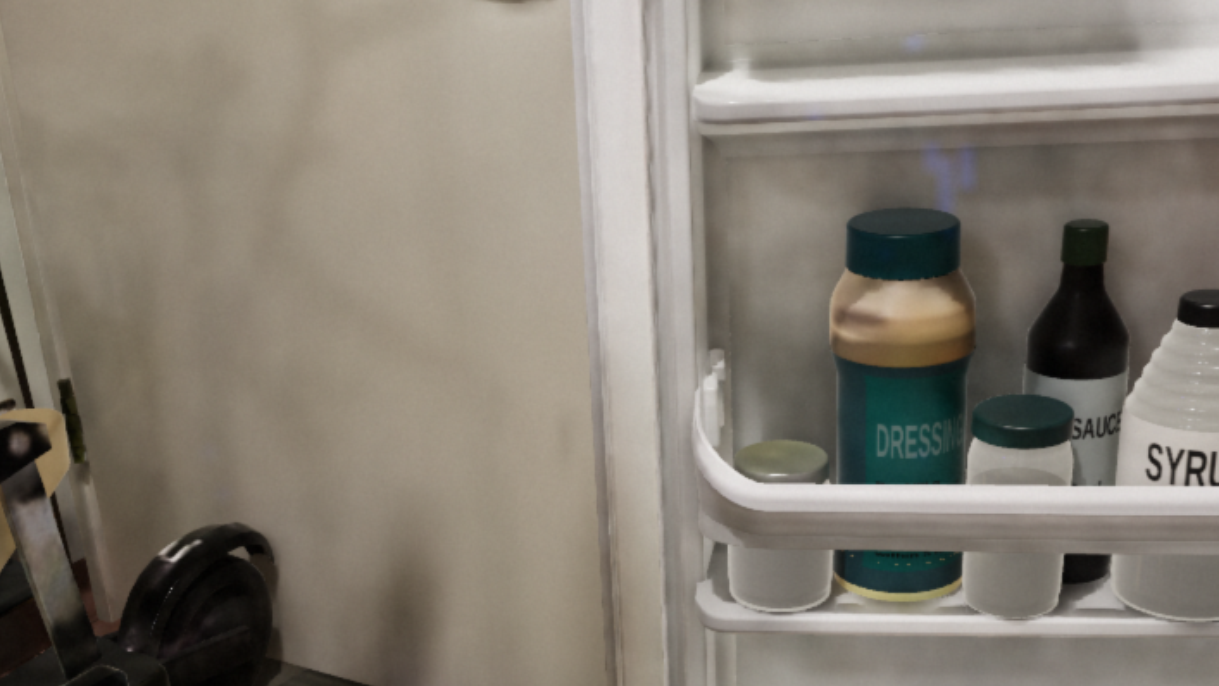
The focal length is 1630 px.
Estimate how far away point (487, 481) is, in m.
1.81
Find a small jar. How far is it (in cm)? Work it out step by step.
Position in the image: (793, 586)
Opposite edges: (729, 577), (831, 582)
Size in the image = √((831 - 729)² + (582 - 577)²) = 102 px
Real size ≈ 6.5 cm
Depth = focal length × real size / size in the image = 1630 × 6.5 / 102 = 103.9 cm
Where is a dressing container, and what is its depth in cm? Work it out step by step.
Position in the image: (890, 400)
Opposite edges: (829, 345), (975, 345)
Size in the image = 975 - 829 = 146 px
Real size ≈ 8.7 cm
Depth = focal length × real size / size in the image = 1630 × 8.7 / 146 = 97.1 cm
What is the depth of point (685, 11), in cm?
94.4
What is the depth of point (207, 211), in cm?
190.3
